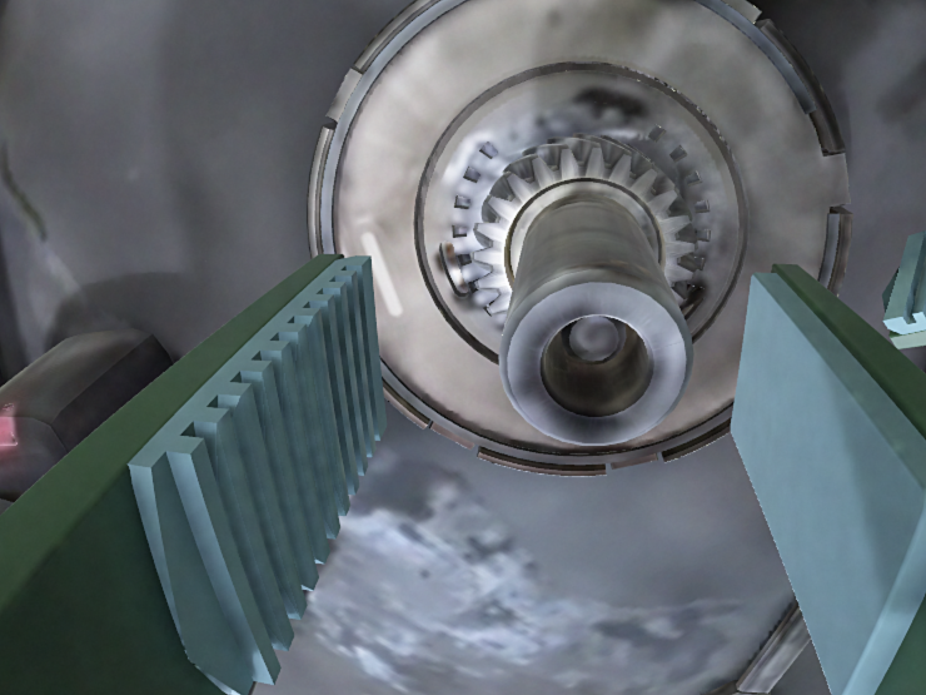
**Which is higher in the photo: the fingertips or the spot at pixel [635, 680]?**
the fingertips

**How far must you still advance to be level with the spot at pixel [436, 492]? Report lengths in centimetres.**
9.8 centimetres

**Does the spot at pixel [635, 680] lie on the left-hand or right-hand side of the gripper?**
right

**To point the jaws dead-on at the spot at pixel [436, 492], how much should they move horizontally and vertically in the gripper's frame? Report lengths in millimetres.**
left: 42 millimetres and down: 98 millimetres

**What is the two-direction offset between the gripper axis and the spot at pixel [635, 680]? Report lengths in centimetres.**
right: 3.1 centimetres and down: 20.2 centimetres

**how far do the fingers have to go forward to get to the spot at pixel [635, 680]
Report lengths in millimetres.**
99 millimetres

